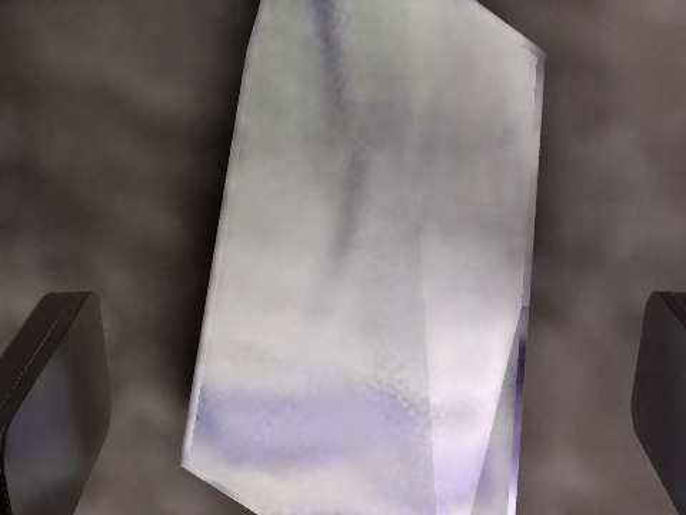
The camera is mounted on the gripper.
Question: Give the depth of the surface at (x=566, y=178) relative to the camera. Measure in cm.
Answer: I'd say 14.3 cm.

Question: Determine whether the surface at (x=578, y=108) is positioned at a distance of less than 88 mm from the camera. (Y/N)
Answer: N

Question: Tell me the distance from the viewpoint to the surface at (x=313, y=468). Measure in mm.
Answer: Estimated at 134 mm.

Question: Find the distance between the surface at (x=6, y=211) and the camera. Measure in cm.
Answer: The surface at (x=6, y=211) sits about 14.7 cm away.

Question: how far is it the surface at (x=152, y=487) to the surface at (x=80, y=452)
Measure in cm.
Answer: Somewhere around 4.6 cm.

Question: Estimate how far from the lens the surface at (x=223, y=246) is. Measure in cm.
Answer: I'd say 13.3 cm.

